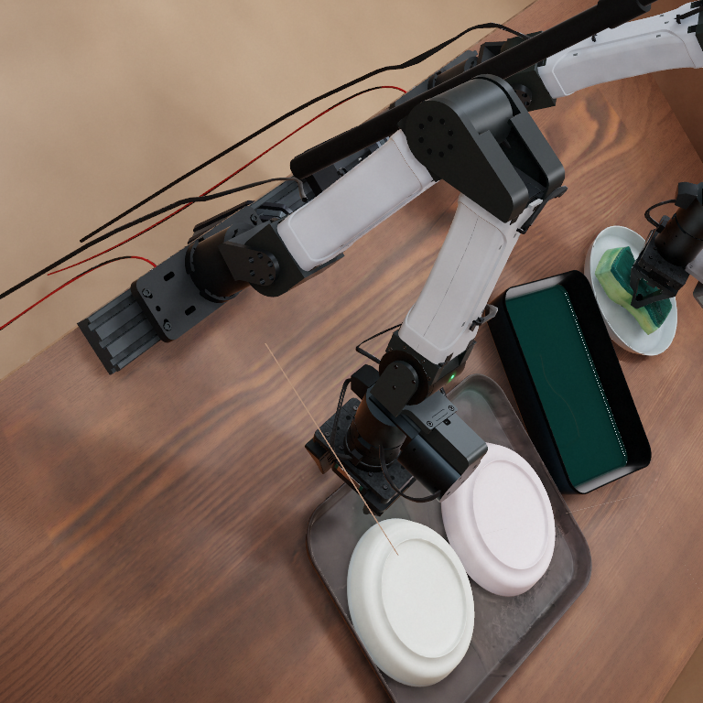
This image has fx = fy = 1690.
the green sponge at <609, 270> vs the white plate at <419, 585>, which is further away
the green sponge
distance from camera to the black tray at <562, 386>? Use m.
2.13 m
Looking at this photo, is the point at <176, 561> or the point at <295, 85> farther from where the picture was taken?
the point at <295, 85>
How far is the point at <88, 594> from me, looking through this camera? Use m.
1.56 m
